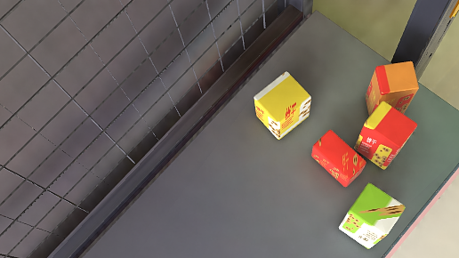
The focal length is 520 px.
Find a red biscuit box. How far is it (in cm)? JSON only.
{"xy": [386, 129], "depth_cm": 66.2}
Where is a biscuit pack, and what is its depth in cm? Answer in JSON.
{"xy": [283, 103], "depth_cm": 72.1}
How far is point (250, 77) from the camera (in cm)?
84.2
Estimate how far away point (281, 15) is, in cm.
83.8
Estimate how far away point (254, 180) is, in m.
0.767
